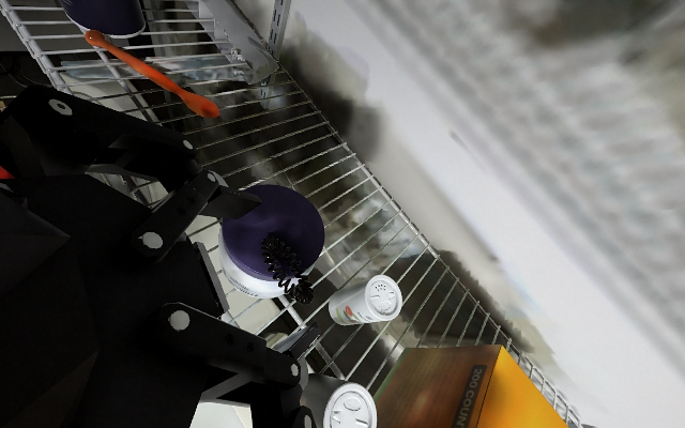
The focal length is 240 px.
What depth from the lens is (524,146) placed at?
0.272 m

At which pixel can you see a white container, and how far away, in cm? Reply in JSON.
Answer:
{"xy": [382, 305], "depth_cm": 22.2}

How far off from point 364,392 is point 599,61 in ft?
1.110

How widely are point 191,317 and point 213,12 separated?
49.6cm

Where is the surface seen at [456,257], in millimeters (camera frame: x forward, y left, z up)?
(408, -194, -74)

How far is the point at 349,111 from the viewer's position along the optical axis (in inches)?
16.42

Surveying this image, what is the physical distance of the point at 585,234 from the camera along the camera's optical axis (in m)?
0.272

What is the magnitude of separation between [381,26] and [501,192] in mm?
269

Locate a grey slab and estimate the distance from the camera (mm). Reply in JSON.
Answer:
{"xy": [229, 29], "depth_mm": 382}

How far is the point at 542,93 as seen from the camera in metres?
0.243

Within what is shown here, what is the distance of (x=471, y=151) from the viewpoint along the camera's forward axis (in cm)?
31.3

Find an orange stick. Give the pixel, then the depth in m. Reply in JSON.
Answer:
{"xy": [96, 37], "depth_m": 0.298}

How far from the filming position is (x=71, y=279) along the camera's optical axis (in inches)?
1.67

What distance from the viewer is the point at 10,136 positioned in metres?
0.072

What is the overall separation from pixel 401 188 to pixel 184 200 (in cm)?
36.7

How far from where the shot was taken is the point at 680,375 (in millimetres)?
273

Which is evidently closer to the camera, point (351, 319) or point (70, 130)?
point (70, 130)

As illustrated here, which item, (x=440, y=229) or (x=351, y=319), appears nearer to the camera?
(x=351, y=319)

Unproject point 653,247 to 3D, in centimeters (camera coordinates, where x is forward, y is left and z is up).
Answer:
(24.0, -31.2, -3.4)
